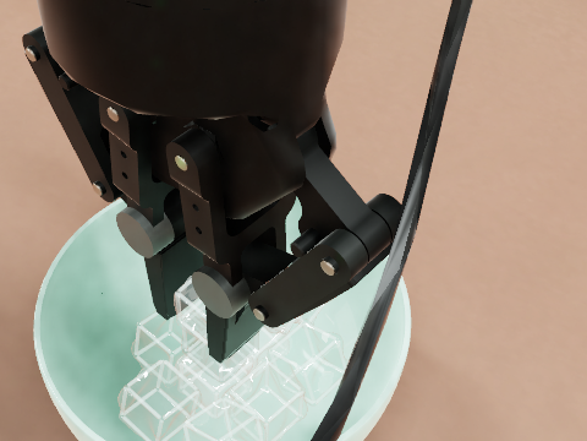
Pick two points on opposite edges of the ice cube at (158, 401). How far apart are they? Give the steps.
True size ≈ 2.9 cm
Edges: (132, 430), (183, 374)
Size in pixels = √((183 - 132)² + (430 - 374)²) = 76 px
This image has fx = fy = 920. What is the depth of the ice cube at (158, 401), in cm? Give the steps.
Distance = focal length · true size / size in pixels = 920 · 2.9 / 76 = 35.1 cm
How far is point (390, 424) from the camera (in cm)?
37.4
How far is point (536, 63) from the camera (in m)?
0.54
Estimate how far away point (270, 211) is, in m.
0.27
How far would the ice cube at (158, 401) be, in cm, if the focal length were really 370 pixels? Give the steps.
Distance = focal length · true size / size in pixels = 370 · 2.9 / 76 = 14.1 cm
